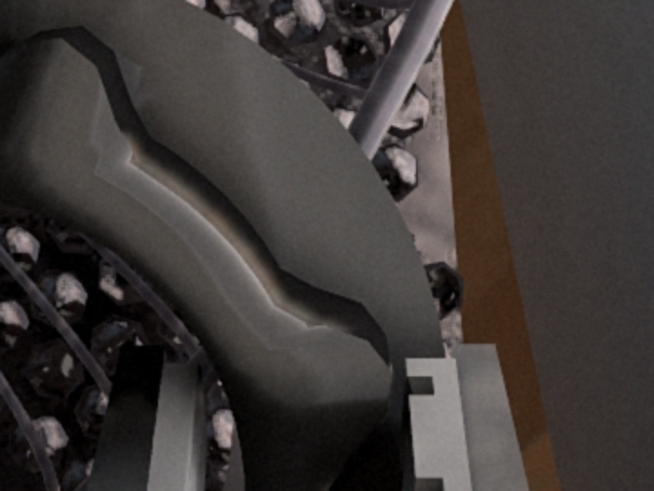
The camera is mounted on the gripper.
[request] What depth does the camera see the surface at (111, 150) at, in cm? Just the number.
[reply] 9.1
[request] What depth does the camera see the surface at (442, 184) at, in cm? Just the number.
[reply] 21.7
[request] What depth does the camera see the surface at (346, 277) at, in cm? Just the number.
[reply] 11.0
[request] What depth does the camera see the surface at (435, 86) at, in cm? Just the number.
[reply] 21.6
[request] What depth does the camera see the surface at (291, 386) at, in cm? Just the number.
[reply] 9.3
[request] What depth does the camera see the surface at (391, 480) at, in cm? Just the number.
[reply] 11.3
